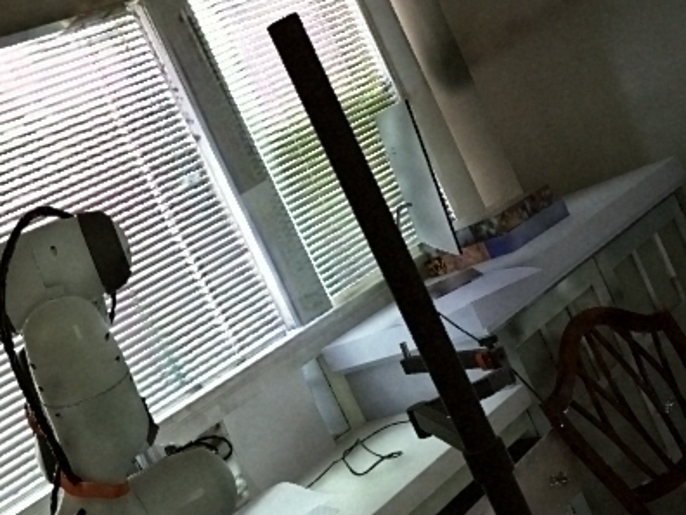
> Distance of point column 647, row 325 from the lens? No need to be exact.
2.8 meters
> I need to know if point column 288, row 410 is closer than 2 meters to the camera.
No
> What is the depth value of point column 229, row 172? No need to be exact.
2.7 meters
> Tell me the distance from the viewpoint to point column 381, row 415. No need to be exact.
2.8 meters
